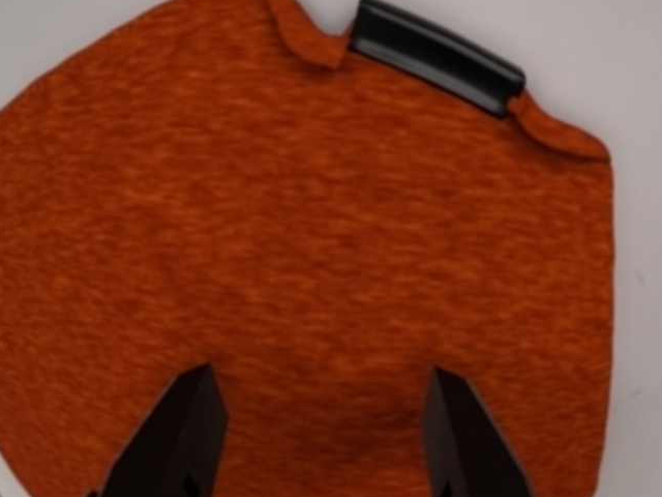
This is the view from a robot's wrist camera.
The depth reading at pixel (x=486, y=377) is four inches.
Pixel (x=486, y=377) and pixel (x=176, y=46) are five inches apart.
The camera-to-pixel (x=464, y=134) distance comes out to four inches.
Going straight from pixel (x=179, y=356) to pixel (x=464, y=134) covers four inches.
